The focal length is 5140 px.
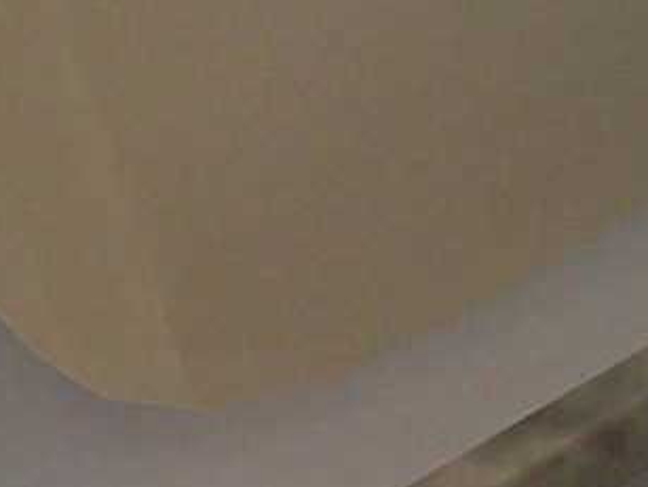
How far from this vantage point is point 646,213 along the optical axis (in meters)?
0.502

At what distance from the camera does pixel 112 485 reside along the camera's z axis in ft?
1.610

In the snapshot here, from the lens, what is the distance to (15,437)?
49.9 cm

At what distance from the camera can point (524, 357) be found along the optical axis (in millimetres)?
491

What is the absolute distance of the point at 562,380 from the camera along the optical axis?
1.598 feet

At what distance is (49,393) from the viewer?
50.3 cm

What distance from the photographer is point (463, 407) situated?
48.7 cm

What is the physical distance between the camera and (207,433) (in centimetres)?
49.3

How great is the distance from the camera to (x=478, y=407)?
0.487 metres
